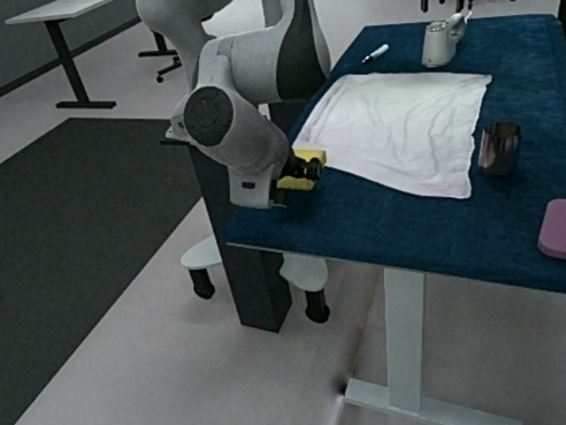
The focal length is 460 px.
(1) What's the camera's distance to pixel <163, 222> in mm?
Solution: 2158 mm
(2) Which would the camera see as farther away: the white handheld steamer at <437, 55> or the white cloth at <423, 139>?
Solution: the white handheld steamer
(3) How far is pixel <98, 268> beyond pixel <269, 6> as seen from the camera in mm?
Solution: 538 mm
